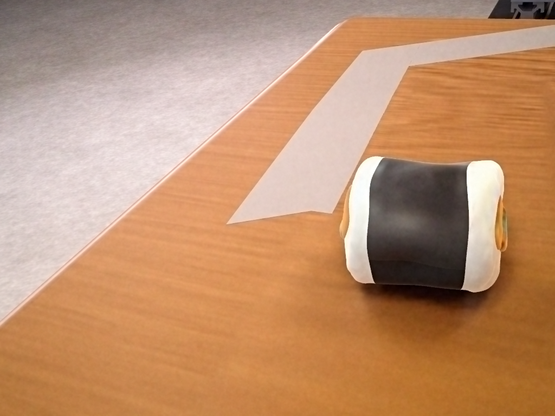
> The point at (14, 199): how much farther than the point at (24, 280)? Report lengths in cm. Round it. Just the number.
31
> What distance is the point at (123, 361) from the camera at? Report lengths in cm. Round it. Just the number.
17
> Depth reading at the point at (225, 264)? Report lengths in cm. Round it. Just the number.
20
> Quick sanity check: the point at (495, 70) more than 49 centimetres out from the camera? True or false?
False.
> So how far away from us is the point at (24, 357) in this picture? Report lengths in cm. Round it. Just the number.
18
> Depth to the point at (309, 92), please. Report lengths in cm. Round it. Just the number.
30
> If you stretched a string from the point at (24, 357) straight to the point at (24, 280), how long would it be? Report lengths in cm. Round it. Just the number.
134
